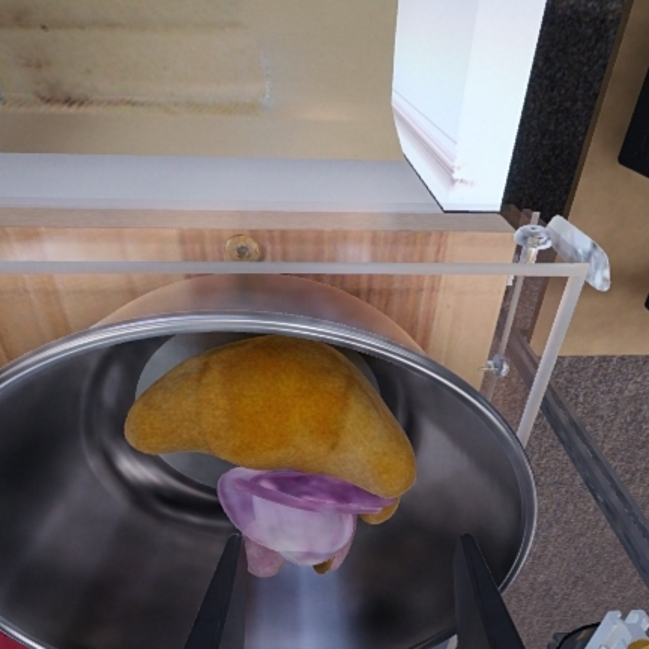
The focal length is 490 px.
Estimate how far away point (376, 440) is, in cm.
9.5
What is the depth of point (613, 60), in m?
0.420
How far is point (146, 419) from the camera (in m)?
0.099
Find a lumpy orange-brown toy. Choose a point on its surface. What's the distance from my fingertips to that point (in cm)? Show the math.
Where the fingertips would meet: pixel (350, 548), depth ≈ 10.9 cm
Lumpy orange-brown toy: pixel (299, 412), depth ≈ 10.0 cm
Ahead = object depth - fingertip depth = 10.0 - 10.9 = -0.9 cm
Right of the fingertips ≈ -1.1 cm
Down from the fingertips ≈ -3.2 cm
Distance = √(ahead² + right² + down²) = √((-0.9)² + (-1.1)² + (-3.2)²) = 3.5 cm
